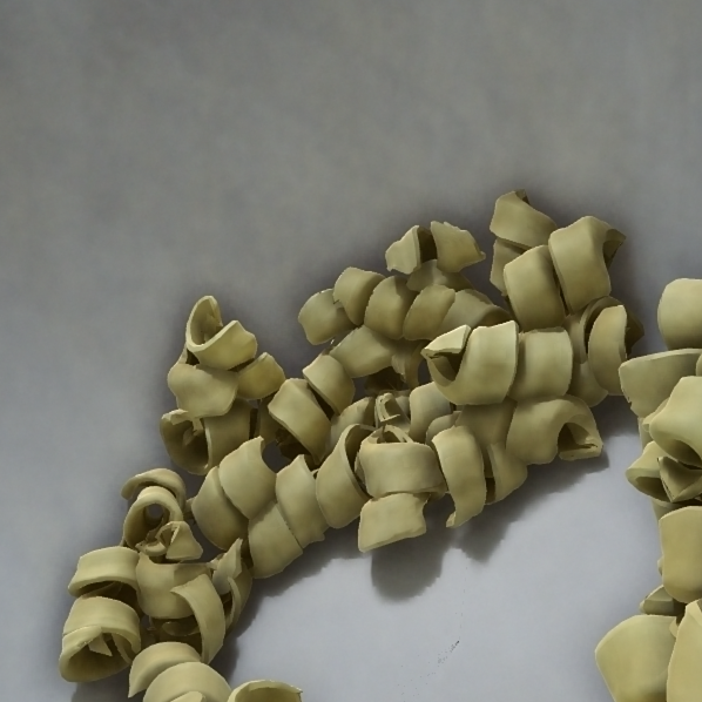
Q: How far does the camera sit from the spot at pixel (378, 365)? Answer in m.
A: The spot at pixel (378, 365) appears at a camera distance of 0.213 m.
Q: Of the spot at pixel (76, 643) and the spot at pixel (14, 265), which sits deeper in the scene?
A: Measured from the camera, the farther of the spot at pixel (76, 643) and the spot at pixel (14, 265) is the spot at pixel (14, 265).
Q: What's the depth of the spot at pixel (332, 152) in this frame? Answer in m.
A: Measured from the camera, the spot at pixel (332, 152) is 0.225 m away.
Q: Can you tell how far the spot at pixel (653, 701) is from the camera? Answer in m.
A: Looking through the camera, the spot at pixel (653, 701) is about 0.116 m away.
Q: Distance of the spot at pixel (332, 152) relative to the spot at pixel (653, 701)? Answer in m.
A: The vector from the spot at pixel (653, 701) to the spot at pixel (332, 152) has a length of 0.153 m.
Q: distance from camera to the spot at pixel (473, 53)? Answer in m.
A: Relative to the camera, the spot at pixel (473, 53) sits at a depth of 0.204 m.
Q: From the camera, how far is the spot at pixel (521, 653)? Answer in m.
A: The scene depth at the spot at pixel (521, 653) is 0.156 m.
